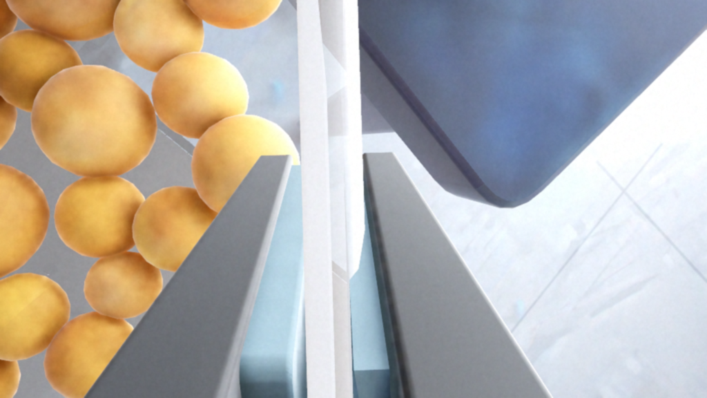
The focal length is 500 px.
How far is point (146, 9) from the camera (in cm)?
10.8
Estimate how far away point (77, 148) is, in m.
0.105
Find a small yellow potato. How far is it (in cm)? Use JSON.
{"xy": [104, 130], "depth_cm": 10.5}
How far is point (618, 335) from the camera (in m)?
1.191
